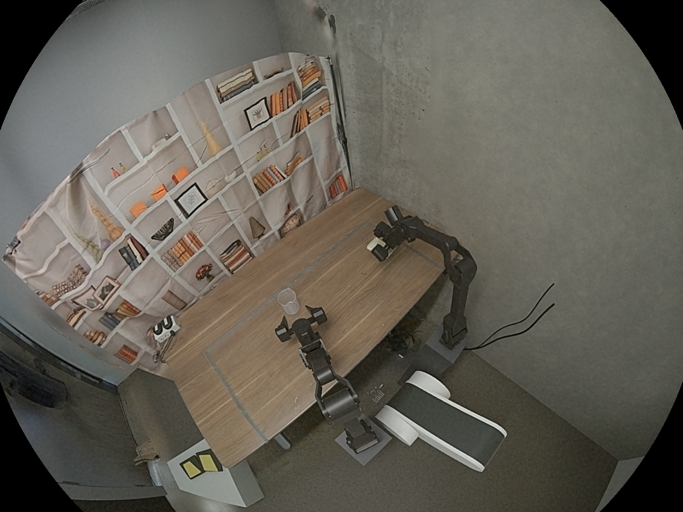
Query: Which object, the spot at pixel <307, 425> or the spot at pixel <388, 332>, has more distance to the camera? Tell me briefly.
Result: The spot at pixel <307, 425>, by depth.
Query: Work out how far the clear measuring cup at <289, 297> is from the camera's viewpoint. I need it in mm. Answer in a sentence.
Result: Its depth is about 1037 millimeters.
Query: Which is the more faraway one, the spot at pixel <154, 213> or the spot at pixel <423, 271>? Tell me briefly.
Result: Looks like the spot at pixel <423, 271>.
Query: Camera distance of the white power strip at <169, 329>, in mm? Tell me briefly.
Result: 949 millimeters or so.
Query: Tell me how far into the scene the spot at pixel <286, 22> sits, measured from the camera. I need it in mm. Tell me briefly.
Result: Maybe 1036 millimeters.
